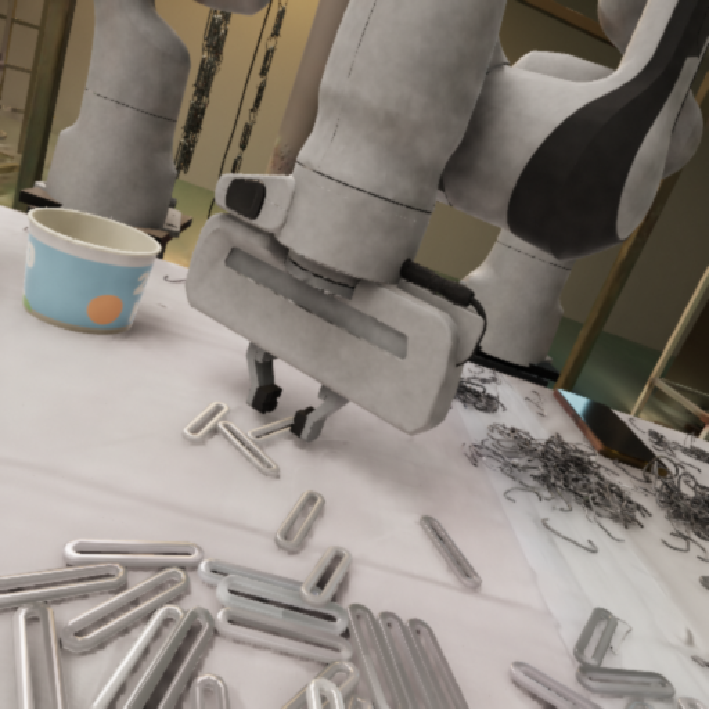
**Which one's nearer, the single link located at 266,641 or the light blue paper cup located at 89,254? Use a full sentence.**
Between the single link located at 266,641 and the light blue paper cup located at 89,254, the lens is nearest to the single link.

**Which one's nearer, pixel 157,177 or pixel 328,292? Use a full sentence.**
Between pixel 157,177 and pixel 328,292, the lens is nearest to pixel 328,292.

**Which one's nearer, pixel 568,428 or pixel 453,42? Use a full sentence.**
Between pixel 568,428 and pixel 453,42, the lens is nearest to pixel 453,42.

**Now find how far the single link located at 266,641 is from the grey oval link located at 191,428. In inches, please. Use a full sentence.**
A straight line from the grey oval link located at 191,428 to the single link located at 266,641 would be 6.4 inches long.

